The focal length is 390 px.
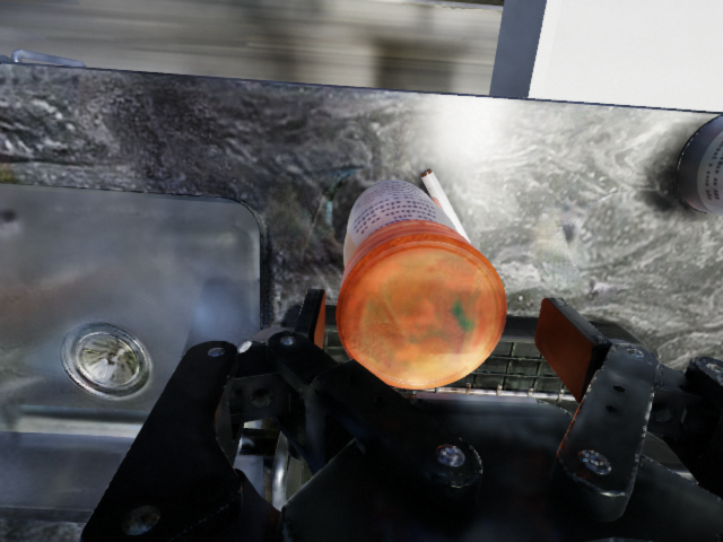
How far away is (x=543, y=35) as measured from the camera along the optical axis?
1.111 feet

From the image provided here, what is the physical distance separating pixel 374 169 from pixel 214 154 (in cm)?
12.6

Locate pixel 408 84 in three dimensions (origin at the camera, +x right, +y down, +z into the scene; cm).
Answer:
(12.5, -49.8, 104.6)

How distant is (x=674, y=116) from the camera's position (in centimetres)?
29.6

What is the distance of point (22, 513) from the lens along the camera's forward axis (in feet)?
1.49

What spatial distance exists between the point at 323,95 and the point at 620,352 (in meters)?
0.26

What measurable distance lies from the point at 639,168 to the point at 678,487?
0.31 meters

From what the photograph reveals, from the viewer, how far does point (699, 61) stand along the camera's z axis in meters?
0.45

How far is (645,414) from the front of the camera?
0.267 feet

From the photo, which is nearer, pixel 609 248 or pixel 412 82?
pixel 609 248

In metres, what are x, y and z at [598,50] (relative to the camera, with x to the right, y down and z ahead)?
(0.267, -0.249, 0.443)

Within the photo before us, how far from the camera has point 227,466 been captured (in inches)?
2.82

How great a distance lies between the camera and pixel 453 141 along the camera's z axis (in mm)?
303

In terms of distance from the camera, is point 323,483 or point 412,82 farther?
point 412,82

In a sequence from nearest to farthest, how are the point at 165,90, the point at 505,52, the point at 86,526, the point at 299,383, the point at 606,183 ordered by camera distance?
the point at 86,526 < the point at 299,383 < the point at 165,90 < the point at 606,183 < the point at 505,52

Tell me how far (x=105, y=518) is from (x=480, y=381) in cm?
34.6

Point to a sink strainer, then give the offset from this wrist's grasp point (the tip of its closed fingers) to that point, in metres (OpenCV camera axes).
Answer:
(121, 358), offset (-0.371, 0.112, 0.393)

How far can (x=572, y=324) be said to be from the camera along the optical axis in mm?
133
